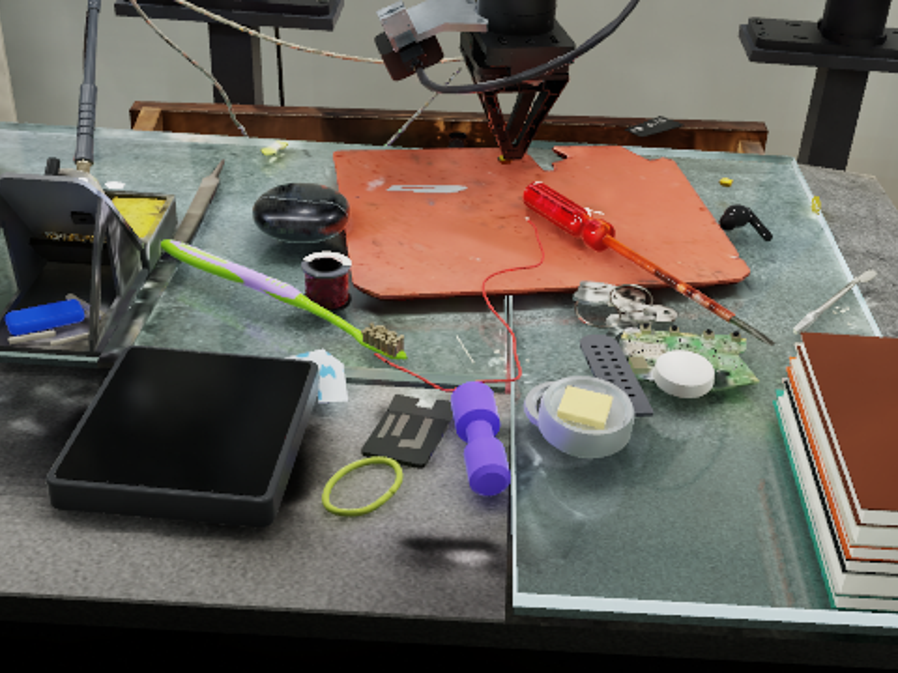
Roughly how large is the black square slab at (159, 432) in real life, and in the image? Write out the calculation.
Physical span ≈ 11.5 cm
Opposite edges: (76, 425), (299, 445)
Apparent span = √((299 − 76)² + (445 − 425)²) = 224 px
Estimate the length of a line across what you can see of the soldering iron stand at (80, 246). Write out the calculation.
Physical span ≈ 10.7 cm
Opposite edges: (73, 355), (85, 172)
Apparent span = √((85 − 73)² + (355 − 172)²) = 183 px
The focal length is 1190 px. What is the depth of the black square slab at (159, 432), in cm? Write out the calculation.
Depth = focal length × physical span / apparent span = 1190 × 11.5 / 224 = 61.1 cm
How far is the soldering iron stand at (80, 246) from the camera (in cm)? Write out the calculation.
Depth = focal length × physical span / apparent span = 1190 × 10.7 / 183 = 69.6 cm
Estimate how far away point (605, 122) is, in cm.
114.7
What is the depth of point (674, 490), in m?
0.632
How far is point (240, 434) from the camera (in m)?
0.621
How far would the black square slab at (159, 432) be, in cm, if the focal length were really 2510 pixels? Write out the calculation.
Depth = focal length × physical span / apparent span = 2510 × 11.5 / 224 = 128.9 cm
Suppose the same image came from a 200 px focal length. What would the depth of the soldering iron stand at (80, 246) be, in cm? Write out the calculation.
Depth = focal length × physical span / apparent span = 200 × 10.7 / 183 = 11.7 cm
